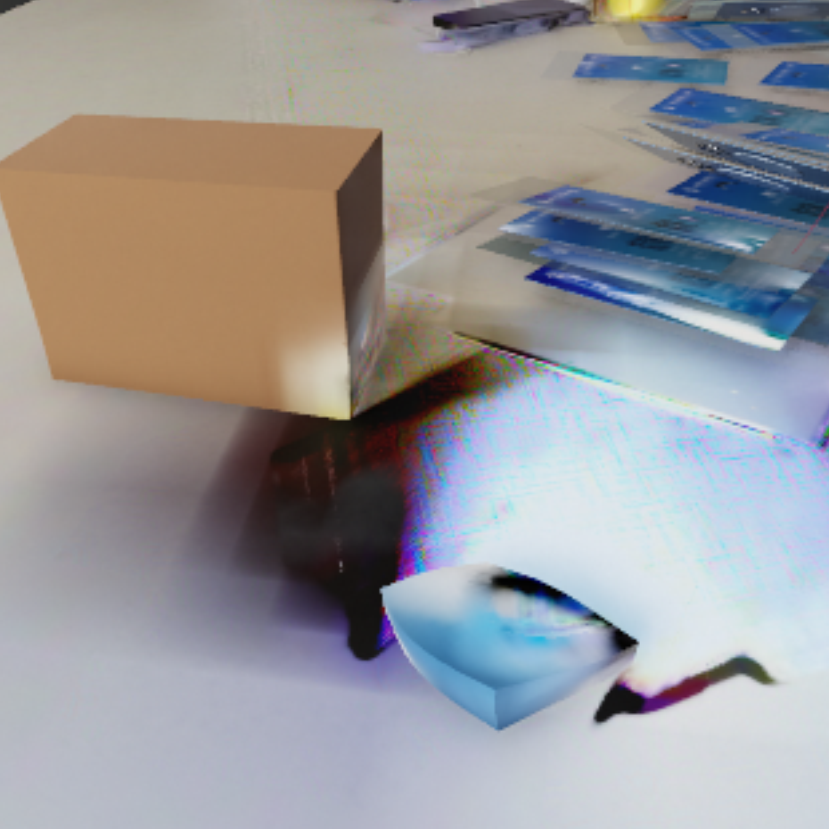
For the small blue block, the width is 57 mm.
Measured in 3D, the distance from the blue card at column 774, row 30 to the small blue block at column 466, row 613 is 878 mm.
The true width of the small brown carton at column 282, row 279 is 173 mm.
